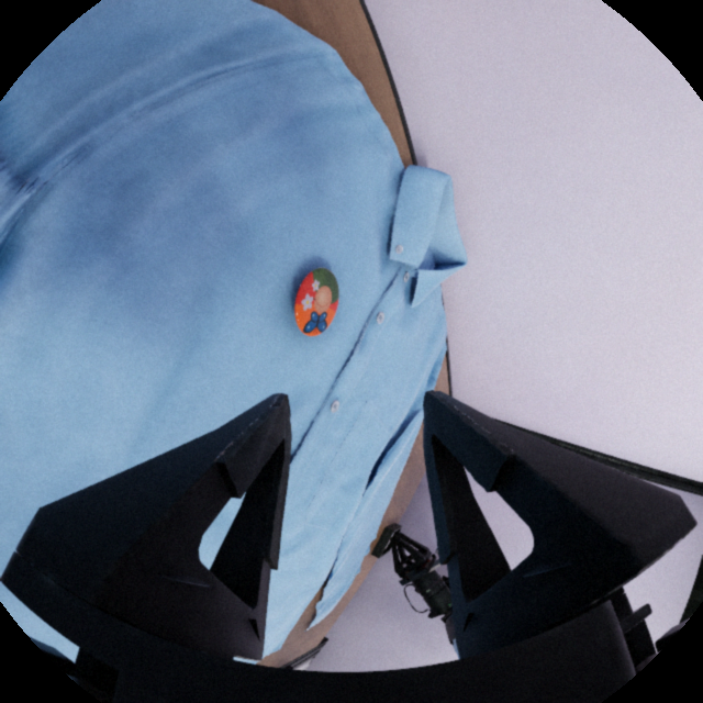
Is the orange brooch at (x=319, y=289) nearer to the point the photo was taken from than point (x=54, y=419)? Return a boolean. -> false
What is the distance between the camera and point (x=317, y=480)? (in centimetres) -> ~25.3 centimetres
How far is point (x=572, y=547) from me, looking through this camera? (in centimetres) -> ~2.6 centimetres
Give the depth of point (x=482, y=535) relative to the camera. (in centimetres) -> ~6.3 centimetres
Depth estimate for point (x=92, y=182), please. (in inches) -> ~2.6 inches
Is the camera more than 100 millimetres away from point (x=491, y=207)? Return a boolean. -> true
